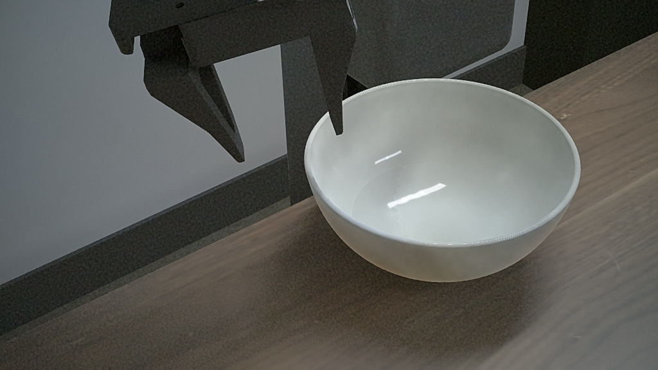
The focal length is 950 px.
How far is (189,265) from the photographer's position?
0.526m

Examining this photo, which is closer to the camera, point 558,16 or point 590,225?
point 590,225

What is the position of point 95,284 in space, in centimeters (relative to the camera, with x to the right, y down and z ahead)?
(-42.6, 18.2, 172.2)

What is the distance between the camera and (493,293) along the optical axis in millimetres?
504

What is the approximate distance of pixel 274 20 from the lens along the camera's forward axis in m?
0.393

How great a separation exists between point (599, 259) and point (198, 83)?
248 mm

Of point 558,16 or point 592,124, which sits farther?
point 558,16

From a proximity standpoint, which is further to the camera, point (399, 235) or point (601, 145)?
point (601, 145)

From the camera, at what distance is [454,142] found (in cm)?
56.0

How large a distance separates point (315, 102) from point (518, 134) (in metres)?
0.516

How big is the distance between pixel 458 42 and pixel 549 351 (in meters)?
0.456

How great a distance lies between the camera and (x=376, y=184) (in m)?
0.550

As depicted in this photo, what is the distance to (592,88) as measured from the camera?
0.652 m

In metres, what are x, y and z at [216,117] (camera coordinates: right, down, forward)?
(-0.051, -0.031, 0.429)

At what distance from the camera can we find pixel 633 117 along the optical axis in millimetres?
624

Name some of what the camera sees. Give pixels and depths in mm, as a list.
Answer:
- white bowl (497, 171): 548 mm

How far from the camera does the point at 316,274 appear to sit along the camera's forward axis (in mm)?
518

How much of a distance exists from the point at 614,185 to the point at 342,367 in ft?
0.705
